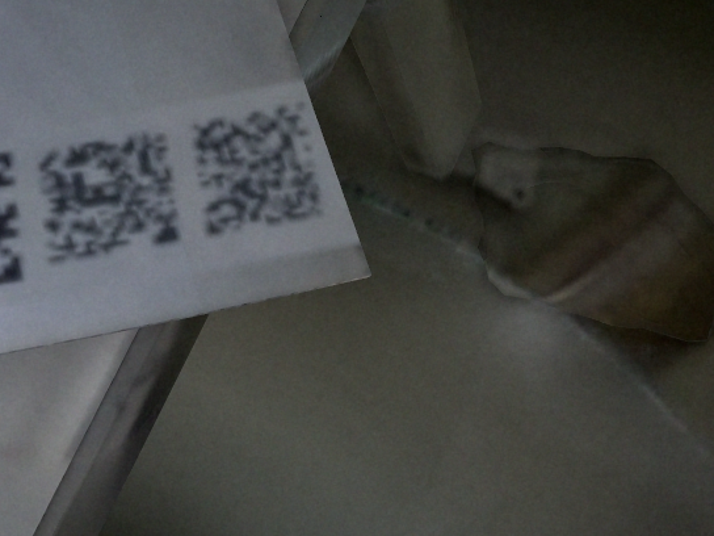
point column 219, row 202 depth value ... 56 centimetres.
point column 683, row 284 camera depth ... 95 centimetres.
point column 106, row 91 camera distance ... 56 centimetres.
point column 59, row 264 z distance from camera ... 53 centimetres.
